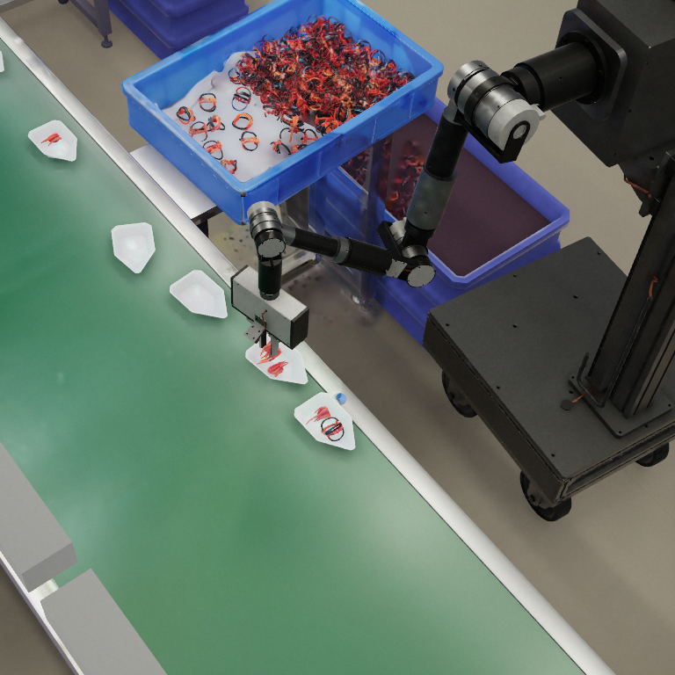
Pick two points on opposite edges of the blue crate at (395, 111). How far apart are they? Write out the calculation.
Physical span: about 62.0 cm
Opposite edges: (170, 162), (390, 23)
Span in the image = sqrt((390 - 170)^2 + (162 - 23)^2) = 260 px
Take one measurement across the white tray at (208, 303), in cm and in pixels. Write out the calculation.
Physical span: about 8.0 cm
Opposite edges: (190, 311), (215, 282)
Span in the image = sqrt((215 - 190)^2 + (311 - 282)^2) = 38 px
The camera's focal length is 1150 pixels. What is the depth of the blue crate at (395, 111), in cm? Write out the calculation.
Depth = focal length * physical span / span in the image = 1150 * 62.0 / 260 = 274.2 cm
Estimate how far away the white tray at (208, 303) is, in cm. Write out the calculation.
Depth = focal length * physical span / span in the image = 1150 * 8.0 / 38 = 242.1 cm
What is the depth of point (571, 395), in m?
2.676
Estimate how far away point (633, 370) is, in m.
2.523
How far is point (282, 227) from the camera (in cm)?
199.8
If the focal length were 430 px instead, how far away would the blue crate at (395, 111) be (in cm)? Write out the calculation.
Depth = focal length * physical span / span in the image = 430 * 62.0 / 260 = 102.5 cm
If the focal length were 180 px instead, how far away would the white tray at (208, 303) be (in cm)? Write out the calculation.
Depth = focal length * physical span / span in the image = 180 * 8.0 / 38 = 37.9 cm
